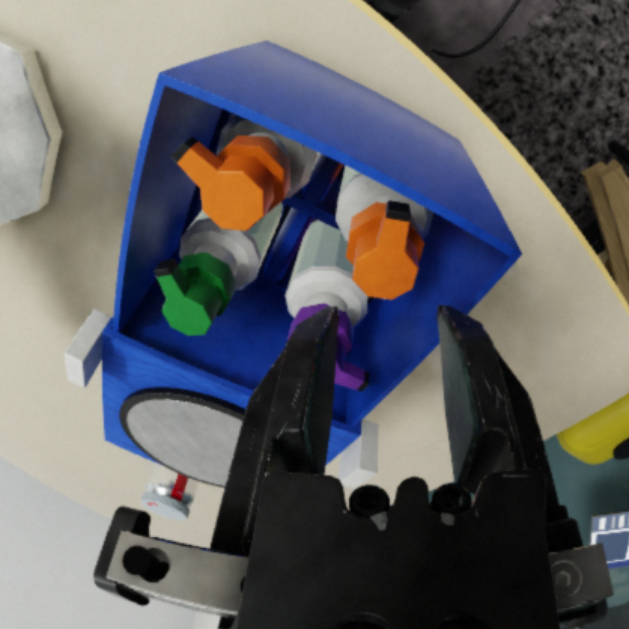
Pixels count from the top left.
As far as I can tell, the stand near (12, 121) is 20 centimeters from the camera.
Relative to the camera, point (264, 447) sits at a depth of 7 centimeters.
The z-distance from the camera to point (35, 390) is 48 centimeters.
Relative to the camera, the round disc near (181, 440) sits at a depth of 20 centimeters.
Between point (503, 169) and the stand near (12, 121), the distance is 32 centimeters.
Of the two, point (521, 6) and point (86, 423), the farther is point (521, 6).
As far as I can tell, point (29, 45) is 18 centimeters from the camera.
The distance between the camera and point (23, 310) comes out to 36 centimeters.
